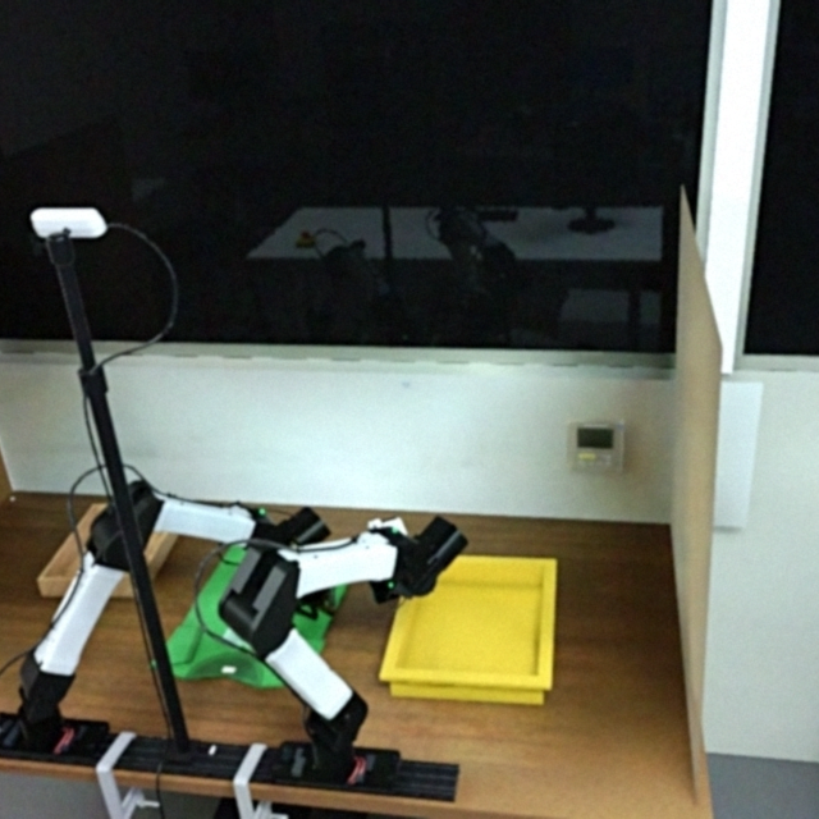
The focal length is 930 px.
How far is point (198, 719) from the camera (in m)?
1.62
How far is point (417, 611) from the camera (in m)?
1.84
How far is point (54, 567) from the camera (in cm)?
198.8
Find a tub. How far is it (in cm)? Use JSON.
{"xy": [431, 648], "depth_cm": 174.8}
